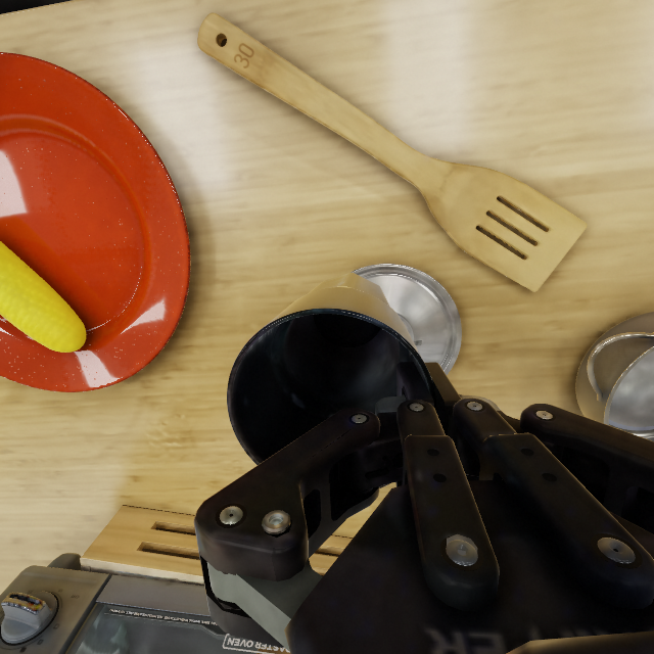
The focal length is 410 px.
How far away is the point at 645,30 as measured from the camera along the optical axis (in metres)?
0.257

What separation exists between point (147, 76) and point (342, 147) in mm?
151

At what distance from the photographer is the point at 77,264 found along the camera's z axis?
0.342 metres

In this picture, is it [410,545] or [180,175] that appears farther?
[180,175]

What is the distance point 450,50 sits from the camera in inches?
10.66

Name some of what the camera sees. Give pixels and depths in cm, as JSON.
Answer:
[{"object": "wooden slotted spatula", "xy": [461, 193], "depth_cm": 28.9}, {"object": "yellow corn", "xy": [59, 321], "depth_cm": 32.8}]

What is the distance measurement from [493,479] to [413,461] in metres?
0.023

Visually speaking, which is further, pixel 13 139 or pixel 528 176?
pixel 13 139

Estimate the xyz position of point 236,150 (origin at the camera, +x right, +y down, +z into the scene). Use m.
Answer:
(-0.068, -0.132, 0.305)

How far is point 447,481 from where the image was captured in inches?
3.35

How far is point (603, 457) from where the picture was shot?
0.104 meters

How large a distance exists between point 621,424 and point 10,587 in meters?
0.527

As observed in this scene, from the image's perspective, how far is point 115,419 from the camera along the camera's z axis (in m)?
0.392

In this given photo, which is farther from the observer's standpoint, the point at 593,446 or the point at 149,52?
the point at 149,52

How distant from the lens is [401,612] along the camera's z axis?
0.213ft

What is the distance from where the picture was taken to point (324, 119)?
0.921 feet

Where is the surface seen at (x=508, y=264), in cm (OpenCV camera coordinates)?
(13.5, -4.7, 30.3)

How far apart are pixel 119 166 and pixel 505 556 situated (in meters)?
0.337
